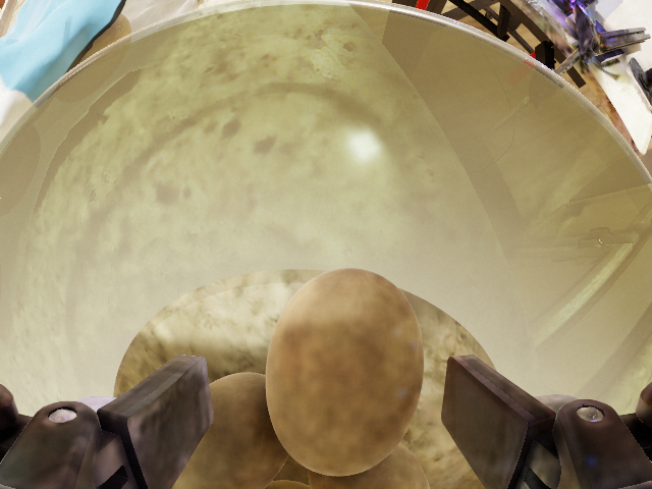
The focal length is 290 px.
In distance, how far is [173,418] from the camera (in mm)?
47

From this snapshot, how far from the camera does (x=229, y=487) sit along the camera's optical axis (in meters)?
0.08

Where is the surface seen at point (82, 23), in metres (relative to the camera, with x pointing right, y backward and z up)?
(-0.130, -0.082, 0.117)

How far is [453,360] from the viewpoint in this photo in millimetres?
65

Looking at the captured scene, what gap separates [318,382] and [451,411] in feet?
0.12

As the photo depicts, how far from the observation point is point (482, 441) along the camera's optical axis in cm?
4.4

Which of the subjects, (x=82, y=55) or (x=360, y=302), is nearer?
(x=360, y=302)

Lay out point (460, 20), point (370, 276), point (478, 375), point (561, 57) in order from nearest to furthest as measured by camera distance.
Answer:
point (478, 375)
point (370, 276)
point (561, 57)
point (460, 20)

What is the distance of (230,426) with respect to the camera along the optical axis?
82 millimetres

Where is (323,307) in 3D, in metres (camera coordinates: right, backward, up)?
(-0.001, -0.070, -0.015)

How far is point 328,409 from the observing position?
63 millimetres

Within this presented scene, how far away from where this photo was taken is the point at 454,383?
63 mm

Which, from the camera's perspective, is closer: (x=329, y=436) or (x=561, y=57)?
(x=329, y=436)

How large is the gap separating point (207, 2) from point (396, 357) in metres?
0.23

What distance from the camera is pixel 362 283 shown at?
7.4 centimetres

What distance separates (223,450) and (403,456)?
7.1cm

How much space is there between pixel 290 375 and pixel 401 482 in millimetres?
74
